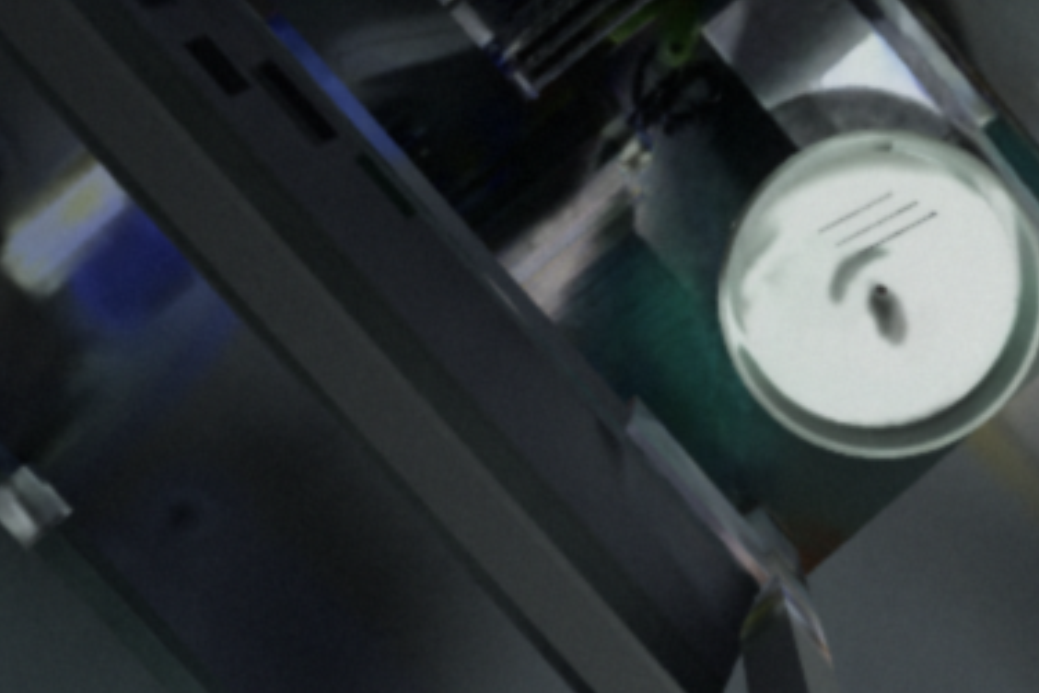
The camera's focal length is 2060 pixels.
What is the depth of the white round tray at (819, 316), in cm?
252.0
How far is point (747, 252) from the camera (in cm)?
254.5
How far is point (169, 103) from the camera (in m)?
1.894
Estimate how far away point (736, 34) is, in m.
2.566
